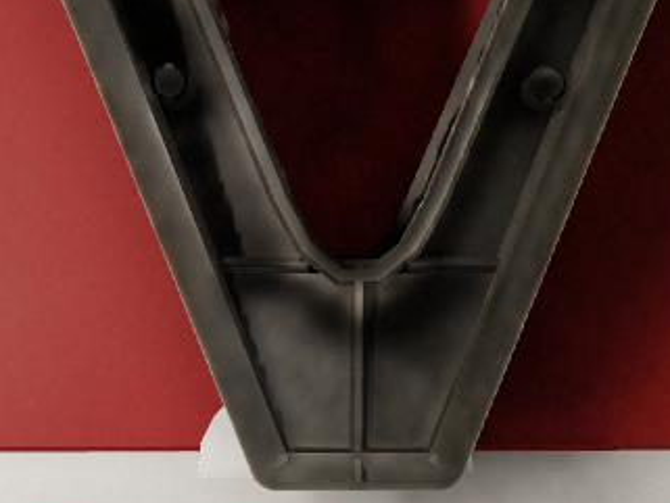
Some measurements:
Q1. Depth reading at the spot at (560, 322)?
A) 10.4 centimeters
B) 22.0 centimeters
C) 15.1 centimeters
A1. C

Q2. Depth estimate for the spot at (635, 170), please.
A) 7.9 centimeters
B) 15.6 centimeters
A2. B

Q3. What's the distance from my viewpoint to the spot at (63, 456)?
A) 14.8 centimeters
B) 26.1 centimeters
A3. A

Q4. From where this photo was taken, how far away is the spot at (130, 284)?
A) 4.9 centimeters
B) 15.3 centimeters
C) 2.8 centimeters
D) 8.7 centimeters
A4. B

